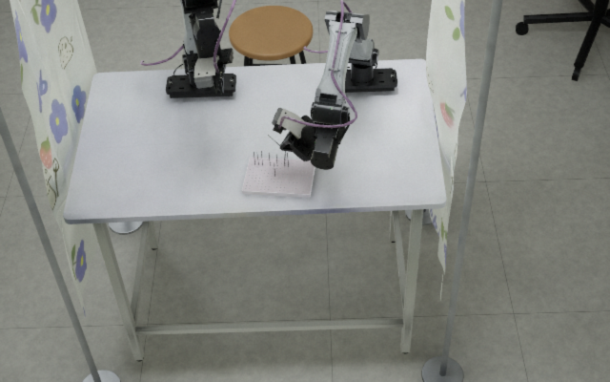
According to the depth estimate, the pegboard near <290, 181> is 7.6 ft from the camera.
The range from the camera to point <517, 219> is 10.5 ft.
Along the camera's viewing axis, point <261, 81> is 8.6 ft out.
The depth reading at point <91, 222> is 7.4 ft.
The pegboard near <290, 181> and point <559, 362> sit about 3.6 ft from each other.
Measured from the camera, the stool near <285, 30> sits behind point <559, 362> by 1.6 ft.
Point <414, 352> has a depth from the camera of 9.3 ft.
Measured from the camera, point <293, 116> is 7.2 ft away.
